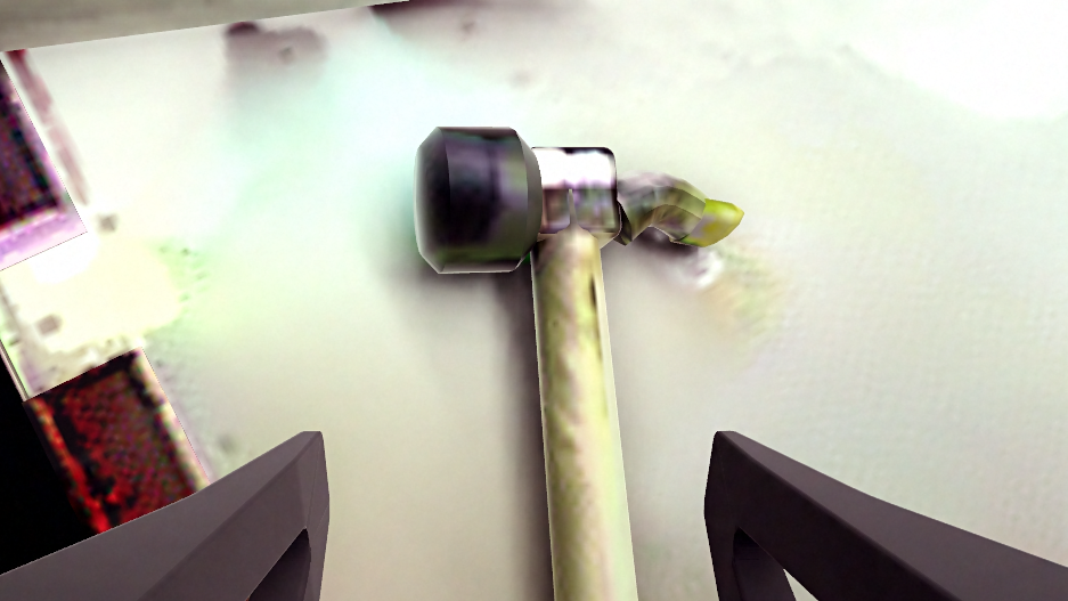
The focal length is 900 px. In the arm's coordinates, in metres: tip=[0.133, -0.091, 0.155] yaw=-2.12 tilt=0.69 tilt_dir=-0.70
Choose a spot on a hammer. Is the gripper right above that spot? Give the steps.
Hammer: pixel (487, 178)
Where the gripper would land: (455, 490)
Gap right in the image ≈ 0.004 m
Gap up in the image ≈ 0.068 m
Image right, in the arm's axes = (cos(yaw), sin(yaw)) = (cos(-2.12), sin(-2.12)) = (-0.522, -0.853)
Image up, in the arm's axes = (-sin(yaw), cos(yaw)) = (0.853, -0.522)
Move = gap right * image right + gap up * image up = 0.004 * (-0.522, -0.853) + 0.068 * (0.853, -0.522) = (0.056, -0.039) m
Target = tip + move = (0.133, -0.091) + (0.056, -0.039) = (0.189, -0.130) m
Length of the move = sqrt(0.056^2 + (-0.039)^2) = 0.068 m
Lined up (within 0.02 m)? 0.068 >= 0.02, so no
